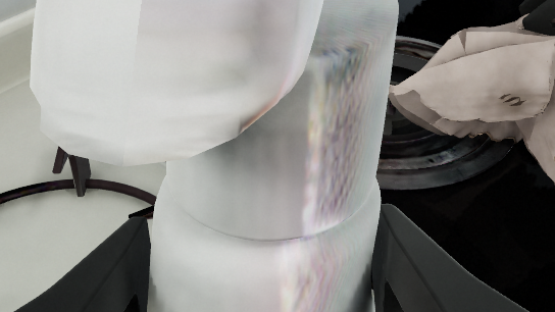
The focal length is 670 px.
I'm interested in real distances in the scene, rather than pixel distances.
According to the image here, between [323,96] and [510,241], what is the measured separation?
1.281 feet

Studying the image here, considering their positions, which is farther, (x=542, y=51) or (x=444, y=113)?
(x=444, y=113)

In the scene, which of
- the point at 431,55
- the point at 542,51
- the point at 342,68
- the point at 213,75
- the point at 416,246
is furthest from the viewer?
the point at 431,55

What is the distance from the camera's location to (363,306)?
0.118 metres

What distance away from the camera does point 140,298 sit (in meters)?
0.118

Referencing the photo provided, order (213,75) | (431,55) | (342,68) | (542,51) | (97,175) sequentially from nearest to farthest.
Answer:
(213,75) → (342,68) → (542,51) → (97,175) → (431,55)

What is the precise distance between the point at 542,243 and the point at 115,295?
0.390 m

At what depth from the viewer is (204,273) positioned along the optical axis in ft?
0.313

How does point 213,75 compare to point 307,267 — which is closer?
point 213,75

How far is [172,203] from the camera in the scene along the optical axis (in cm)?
10.2

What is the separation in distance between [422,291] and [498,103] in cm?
34.5

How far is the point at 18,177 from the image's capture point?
1.613 ft

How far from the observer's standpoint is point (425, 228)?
0.446 metres

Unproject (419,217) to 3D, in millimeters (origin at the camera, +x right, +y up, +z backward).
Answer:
(96, -42, -454)

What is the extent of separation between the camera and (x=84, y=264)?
0.101 m

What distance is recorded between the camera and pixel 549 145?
1.396 feet

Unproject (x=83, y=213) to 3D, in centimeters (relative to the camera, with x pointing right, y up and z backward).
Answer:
(-13.5, -4.0, -46.4)

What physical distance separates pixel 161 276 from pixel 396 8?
0.052 m

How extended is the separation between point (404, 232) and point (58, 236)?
38.1cm

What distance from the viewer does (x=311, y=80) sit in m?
0.080

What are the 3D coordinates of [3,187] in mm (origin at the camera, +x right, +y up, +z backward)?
(-199, -23, -484)

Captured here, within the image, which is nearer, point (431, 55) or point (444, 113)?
point (444, 113)
